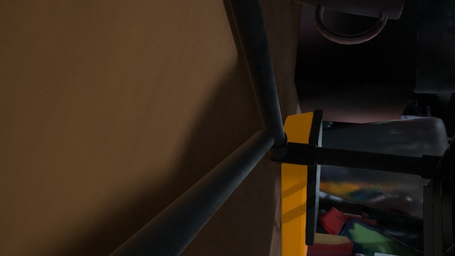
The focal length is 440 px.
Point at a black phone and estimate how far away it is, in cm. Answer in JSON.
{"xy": [312, 220], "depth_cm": 47.9}
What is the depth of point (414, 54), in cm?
49.1
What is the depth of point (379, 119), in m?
0.610
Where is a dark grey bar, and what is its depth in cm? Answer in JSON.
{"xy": [202, 201], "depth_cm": 15.9}
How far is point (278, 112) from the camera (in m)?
0.304
